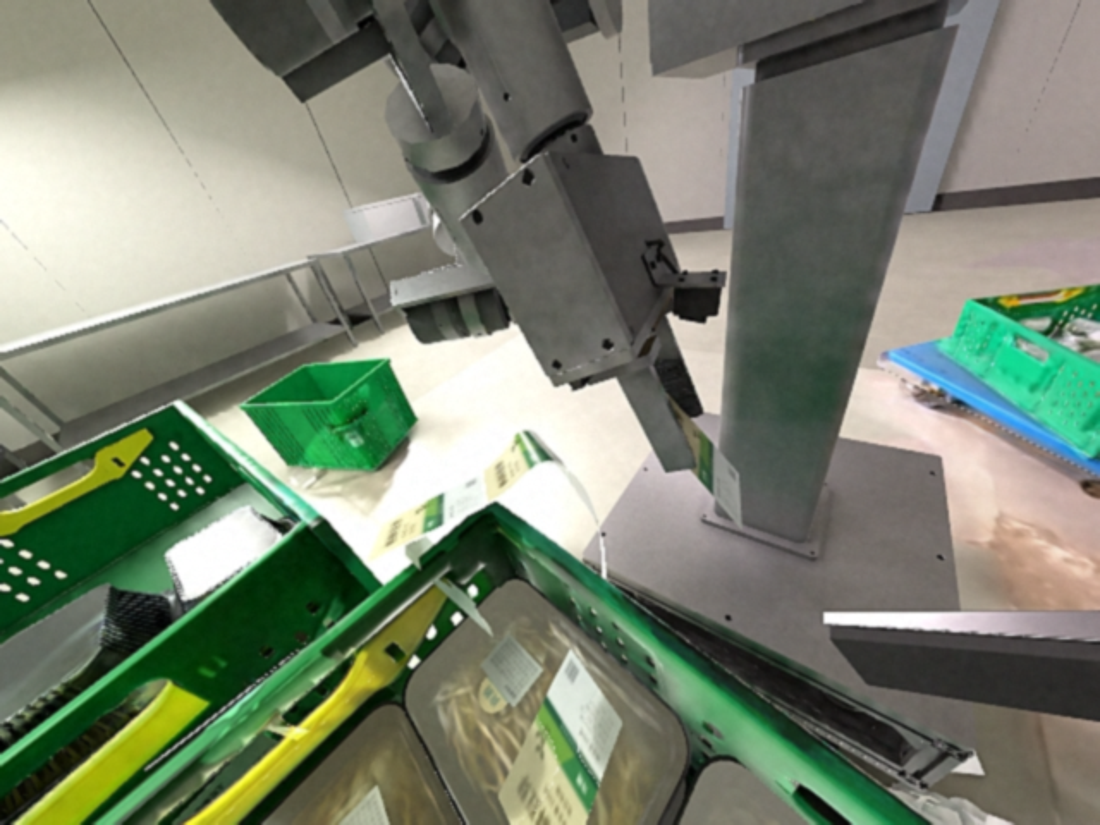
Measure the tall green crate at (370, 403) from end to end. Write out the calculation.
Physical size ≈ 72.1 cm
Opposite edges: (278, 454), (398, 379)
Size in the image = √((398 − 278)² + (454 − 379)²) = 142 px
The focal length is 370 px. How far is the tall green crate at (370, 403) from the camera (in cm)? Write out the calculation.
Depth = focal length × physical size ÷ size in the image = 370 × 72.1 ÷ 142 = 187.9 cm
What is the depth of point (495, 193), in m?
0.14
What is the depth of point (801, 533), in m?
0.60
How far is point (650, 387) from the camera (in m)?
0.21
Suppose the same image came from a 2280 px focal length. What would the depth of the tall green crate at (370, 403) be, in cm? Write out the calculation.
Depth = focal length × physical size ÷ size in the image = 2280 × 72.1 ÷ 142 = 1157.7 cm
